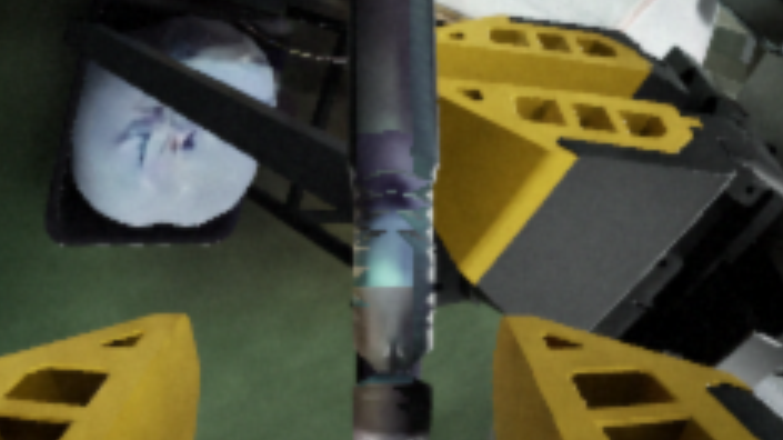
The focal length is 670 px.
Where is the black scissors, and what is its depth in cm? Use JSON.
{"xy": [408, 158], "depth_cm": 8.6}
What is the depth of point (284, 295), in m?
1.577
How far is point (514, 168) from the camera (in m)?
0.121
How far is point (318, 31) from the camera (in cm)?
133.2
